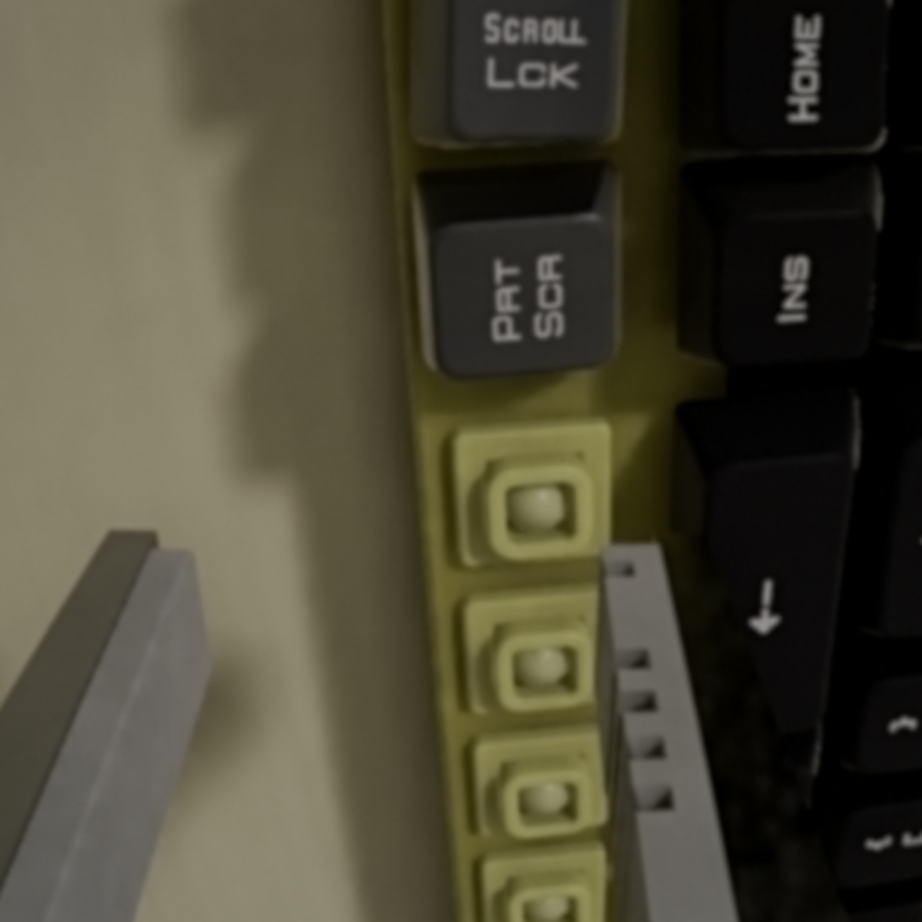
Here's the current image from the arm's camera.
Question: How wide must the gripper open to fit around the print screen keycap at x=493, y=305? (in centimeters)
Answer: Roughly 1.7 centimeters

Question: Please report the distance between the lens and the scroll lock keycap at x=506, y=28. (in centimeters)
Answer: Roughly 9.1 centimeters

